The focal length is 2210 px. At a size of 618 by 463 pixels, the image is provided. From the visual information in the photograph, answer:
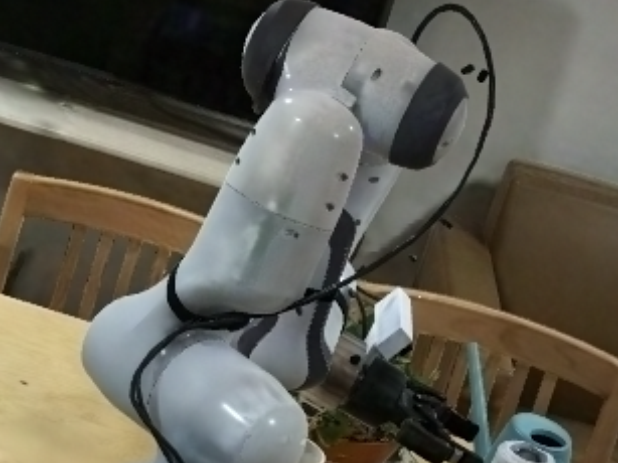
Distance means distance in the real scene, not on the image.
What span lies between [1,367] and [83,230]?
495mm

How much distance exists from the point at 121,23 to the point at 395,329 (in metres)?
1.862

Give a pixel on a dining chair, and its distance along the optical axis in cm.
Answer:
(99, 200), 342.6 cm

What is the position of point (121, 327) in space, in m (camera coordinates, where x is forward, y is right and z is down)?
(2.045, -0.173, 0.089)

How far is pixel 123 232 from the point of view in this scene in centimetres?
343.9

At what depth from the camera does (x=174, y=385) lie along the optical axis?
1.993 meters

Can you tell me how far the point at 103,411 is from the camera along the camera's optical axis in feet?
9.687

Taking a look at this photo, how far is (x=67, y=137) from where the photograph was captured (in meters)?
4.026

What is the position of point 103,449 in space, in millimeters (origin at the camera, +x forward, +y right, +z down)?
(2848, -265, 282)

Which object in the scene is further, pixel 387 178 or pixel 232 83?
pixel 232 83

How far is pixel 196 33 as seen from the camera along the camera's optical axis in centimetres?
415.2

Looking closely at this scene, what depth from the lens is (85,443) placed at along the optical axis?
9.347 feet

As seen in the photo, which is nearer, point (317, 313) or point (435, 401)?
point (317, 313)

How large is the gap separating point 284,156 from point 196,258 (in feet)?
0.423

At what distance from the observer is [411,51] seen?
204.8 centimetres

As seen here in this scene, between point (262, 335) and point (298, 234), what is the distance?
35.1 centimetres

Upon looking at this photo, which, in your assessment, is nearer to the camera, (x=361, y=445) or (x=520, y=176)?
(x=361, y=445)

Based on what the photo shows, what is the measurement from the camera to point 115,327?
2051mm
